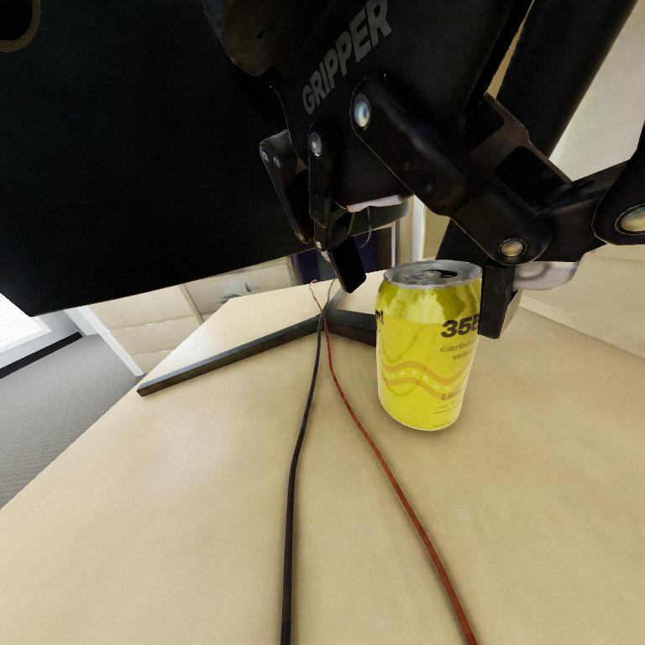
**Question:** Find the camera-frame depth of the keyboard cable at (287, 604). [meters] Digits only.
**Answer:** 0.090

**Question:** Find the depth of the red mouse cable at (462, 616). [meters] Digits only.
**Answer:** 0.082

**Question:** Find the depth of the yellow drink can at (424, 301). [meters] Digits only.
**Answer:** 0.101

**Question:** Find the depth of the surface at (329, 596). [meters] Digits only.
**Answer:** 0.095

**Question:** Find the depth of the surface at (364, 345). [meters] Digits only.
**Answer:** 0.266

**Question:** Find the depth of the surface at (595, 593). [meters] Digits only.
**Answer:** 0.083

